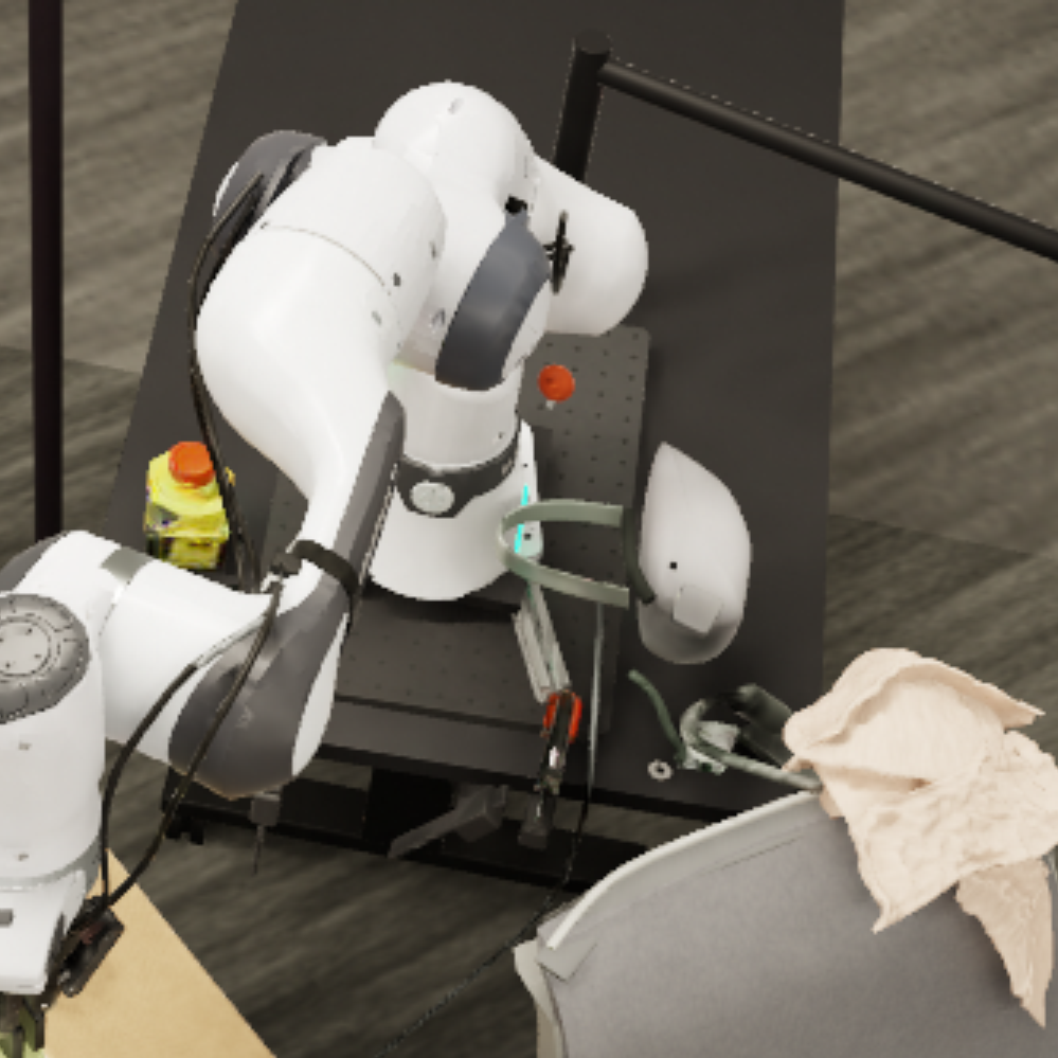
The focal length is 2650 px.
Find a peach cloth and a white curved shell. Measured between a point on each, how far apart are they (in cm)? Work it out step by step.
Peach cloth: at (891, 745), depth ≈ 181.2 cm
White curved shell: at (713, 563), depth ≈ 204.6 cm
Gap across the image ≈ 16.3 cm
Depth gap = 204.6 − 181.2 = 23.4 cm
Straight-line distance = √(gap across the image² + depth gap²) = √(16.3² + 23.4²) = 28.5 cm
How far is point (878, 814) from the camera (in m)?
1.794
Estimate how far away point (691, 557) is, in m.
2.045
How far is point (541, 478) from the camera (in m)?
2.270
